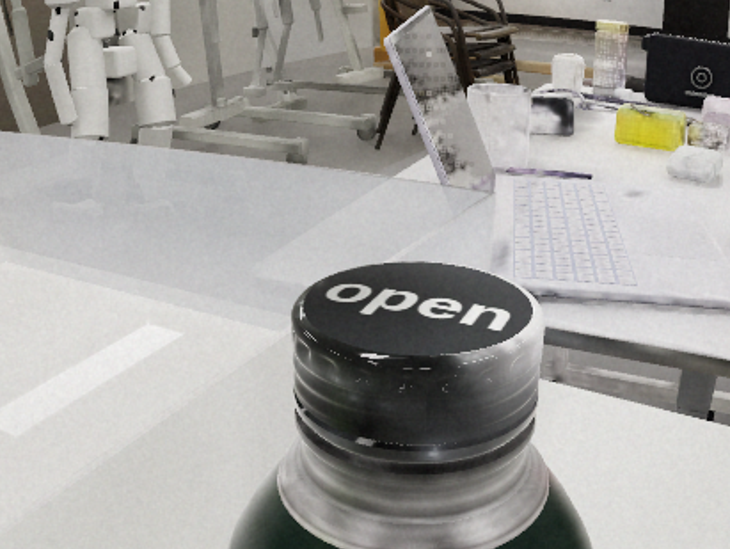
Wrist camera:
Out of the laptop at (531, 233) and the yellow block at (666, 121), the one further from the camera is the yellow block.
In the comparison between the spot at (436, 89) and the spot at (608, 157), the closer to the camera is the spot at (436, 89).
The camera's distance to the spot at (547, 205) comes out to 93.2 cm.
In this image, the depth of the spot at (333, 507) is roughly 12.3 cm.
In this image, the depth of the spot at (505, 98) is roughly 105.7 cm.
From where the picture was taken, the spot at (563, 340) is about 67.7 cm away.
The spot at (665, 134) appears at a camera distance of 123.4 cm.
